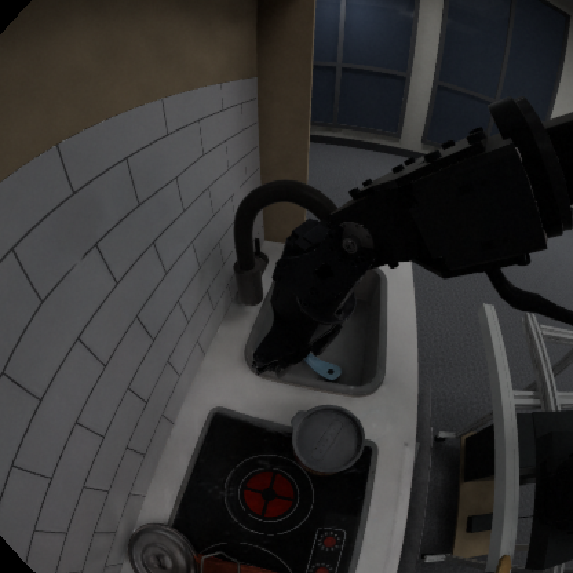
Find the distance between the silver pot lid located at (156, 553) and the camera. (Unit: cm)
15.5
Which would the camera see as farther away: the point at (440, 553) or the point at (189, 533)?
point at (440, 553)
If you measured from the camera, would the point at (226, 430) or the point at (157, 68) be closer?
point at (157, 68)
